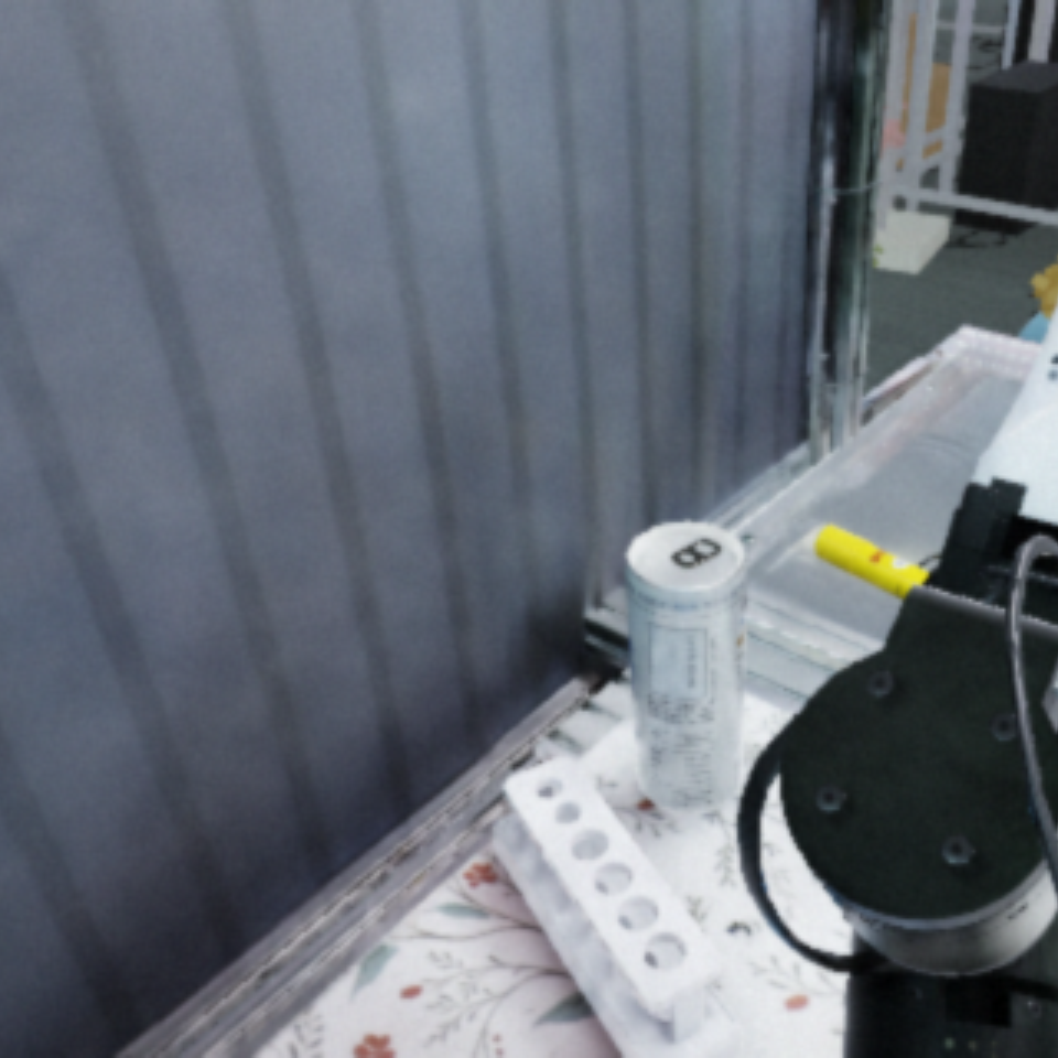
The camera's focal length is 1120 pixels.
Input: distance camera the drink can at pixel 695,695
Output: Estimated at 52.8 cm.
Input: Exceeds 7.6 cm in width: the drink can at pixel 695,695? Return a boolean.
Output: false
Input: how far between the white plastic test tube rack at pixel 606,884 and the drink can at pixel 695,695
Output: Best guess: 9.7 cm.
